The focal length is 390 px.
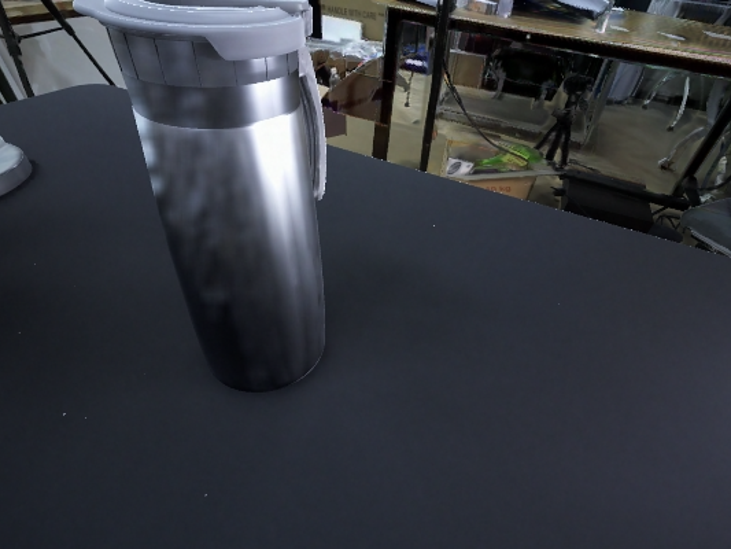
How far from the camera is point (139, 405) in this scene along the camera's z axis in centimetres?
28.3

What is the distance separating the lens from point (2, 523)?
0.227 metres

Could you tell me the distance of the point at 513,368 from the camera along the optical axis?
1.051 feet

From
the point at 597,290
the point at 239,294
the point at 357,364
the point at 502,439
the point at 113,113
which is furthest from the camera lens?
the point at 113,113

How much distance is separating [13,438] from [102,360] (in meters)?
0.067

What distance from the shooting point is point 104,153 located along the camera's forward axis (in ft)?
1.843

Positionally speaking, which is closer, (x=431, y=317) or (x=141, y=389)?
(x=141, y=389)

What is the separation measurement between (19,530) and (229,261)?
0.192 m

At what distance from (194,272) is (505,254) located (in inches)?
13.07

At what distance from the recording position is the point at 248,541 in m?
0.224

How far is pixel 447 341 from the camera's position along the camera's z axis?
13.34 inches

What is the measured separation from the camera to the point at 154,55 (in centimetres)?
15.2

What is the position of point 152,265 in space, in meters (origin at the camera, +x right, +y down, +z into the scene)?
(-0.208, -0.008, 0.393)

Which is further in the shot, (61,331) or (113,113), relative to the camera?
(113,113)

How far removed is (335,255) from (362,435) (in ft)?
0.651

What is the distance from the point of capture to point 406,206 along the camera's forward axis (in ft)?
1.640

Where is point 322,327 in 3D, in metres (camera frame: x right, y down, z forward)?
(-0.032, 0.041, 0.303)
